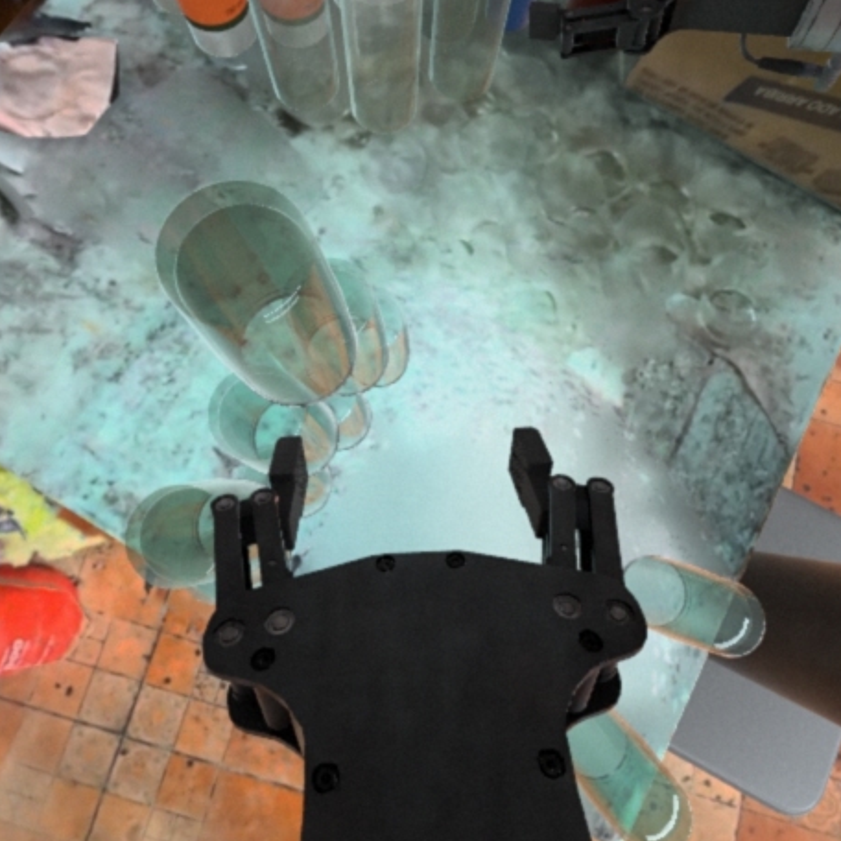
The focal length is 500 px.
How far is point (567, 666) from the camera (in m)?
0.10
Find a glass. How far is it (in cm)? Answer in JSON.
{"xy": [716, 622], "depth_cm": 35.4}
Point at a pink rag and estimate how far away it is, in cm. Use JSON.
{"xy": [74, 80], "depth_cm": 54.0}
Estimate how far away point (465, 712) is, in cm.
8.8
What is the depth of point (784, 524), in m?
0.84
